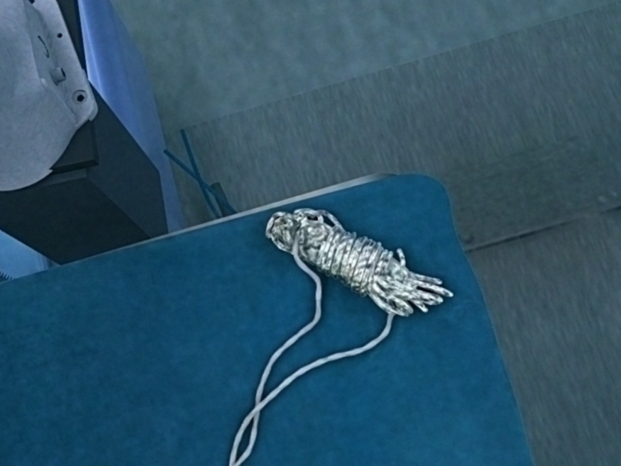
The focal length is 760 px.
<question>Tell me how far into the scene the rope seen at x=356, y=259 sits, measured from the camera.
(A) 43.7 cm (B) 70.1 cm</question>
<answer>B</answer>
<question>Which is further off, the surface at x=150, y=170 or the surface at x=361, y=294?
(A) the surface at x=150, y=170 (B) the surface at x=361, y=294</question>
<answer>A</answer>
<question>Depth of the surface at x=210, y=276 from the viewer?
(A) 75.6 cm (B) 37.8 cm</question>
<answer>A</answer>
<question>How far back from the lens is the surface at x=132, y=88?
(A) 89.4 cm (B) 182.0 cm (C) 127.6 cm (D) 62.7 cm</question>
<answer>C</answer>
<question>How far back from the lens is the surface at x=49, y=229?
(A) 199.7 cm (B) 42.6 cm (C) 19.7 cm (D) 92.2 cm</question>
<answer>D</answer>
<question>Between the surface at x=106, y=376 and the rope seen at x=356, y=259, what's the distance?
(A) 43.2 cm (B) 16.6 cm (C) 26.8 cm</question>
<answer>C</answer>
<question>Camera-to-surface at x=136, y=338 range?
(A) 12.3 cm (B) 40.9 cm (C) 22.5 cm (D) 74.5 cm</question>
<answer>D</answer>
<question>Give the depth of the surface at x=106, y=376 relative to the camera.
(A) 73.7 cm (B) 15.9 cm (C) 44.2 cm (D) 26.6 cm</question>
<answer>A</answer>
